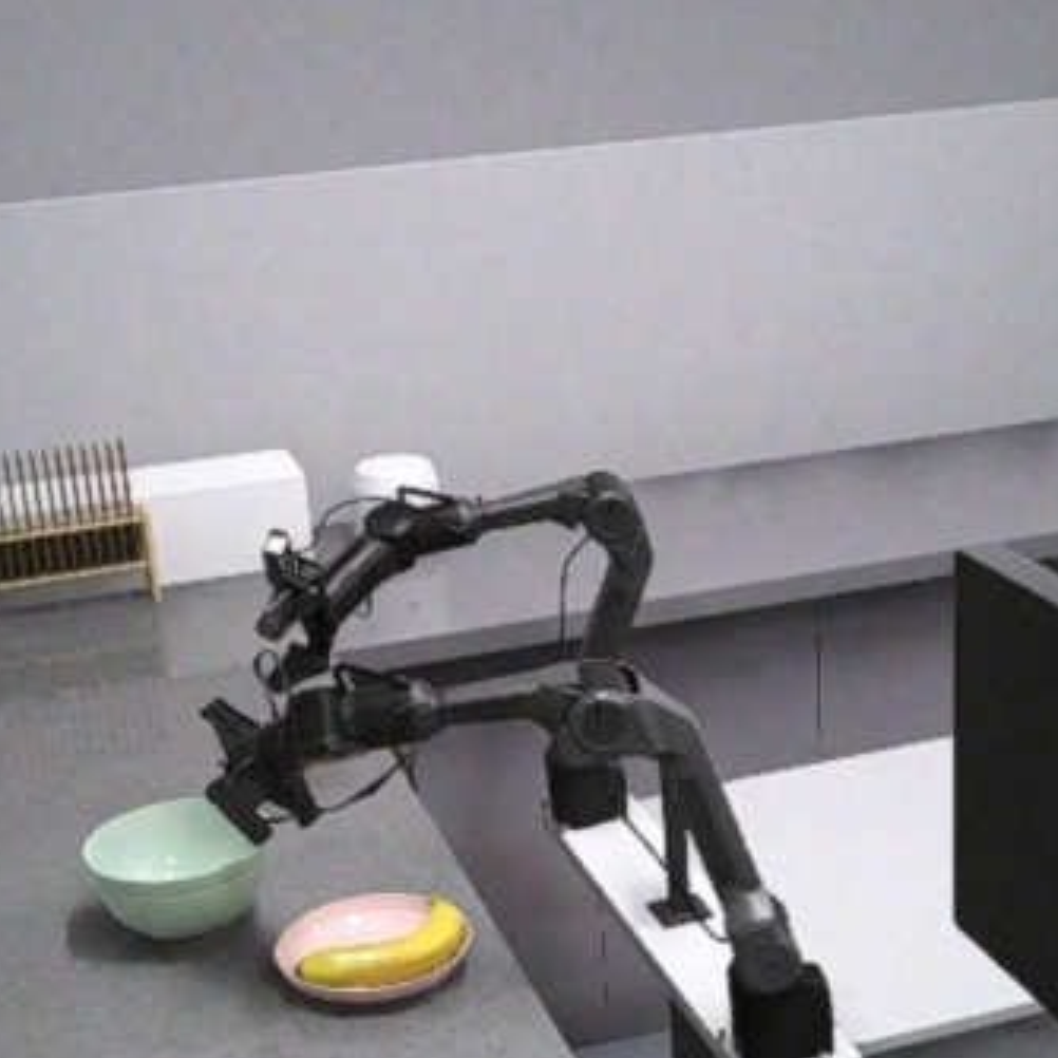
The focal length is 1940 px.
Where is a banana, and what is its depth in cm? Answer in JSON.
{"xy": [334, 967], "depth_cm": 179.5}
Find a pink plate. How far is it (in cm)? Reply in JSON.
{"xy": [362, 910], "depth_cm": 195.0}
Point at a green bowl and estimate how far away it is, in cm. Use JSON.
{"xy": [175, 844], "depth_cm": 204.9}
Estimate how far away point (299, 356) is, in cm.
325.1
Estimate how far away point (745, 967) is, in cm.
178.5
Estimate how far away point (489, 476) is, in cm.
340.8
